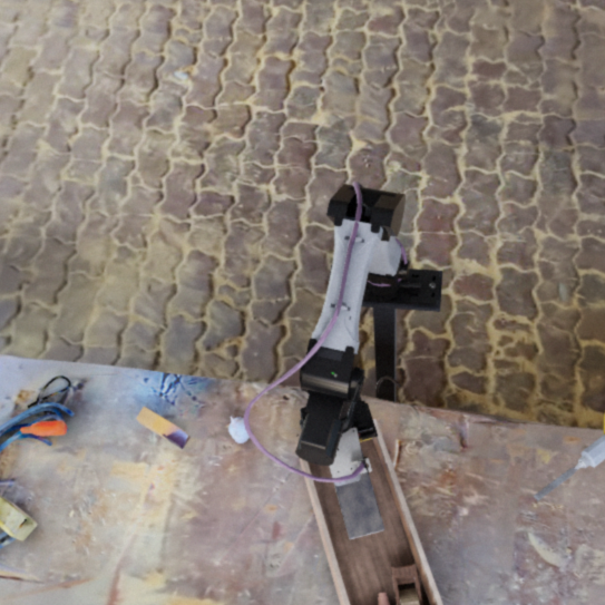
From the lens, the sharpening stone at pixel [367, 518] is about 1.39 m away.
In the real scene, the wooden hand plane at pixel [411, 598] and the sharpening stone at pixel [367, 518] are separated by 0.14 m, point to point.
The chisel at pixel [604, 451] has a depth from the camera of 1.40 m.
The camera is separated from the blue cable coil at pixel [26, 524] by 1.49 m.
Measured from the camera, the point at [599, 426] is 2.26 m away.
